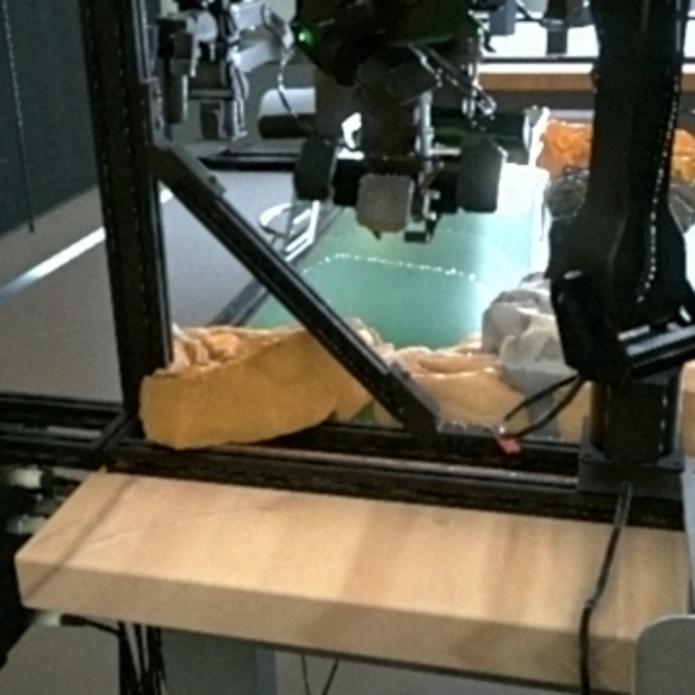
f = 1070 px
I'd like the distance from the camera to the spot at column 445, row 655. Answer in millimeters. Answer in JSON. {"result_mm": 630}
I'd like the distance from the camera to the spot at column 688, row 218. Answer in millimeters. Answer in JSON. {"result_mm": 1279}
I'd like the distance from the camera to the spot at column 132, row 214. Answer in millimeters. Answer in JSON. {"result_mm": 759}
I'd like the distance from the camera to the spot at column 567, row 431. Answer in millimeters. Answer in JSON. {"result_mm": 772}
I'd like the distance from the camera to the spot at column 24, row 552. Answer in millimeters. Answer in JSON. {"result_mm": 686}
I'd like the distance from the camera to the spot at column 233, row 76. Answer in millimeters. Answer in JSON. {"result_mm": 1598}
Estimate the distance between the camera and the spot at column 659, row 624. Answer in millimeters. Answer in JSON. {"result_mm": 358}
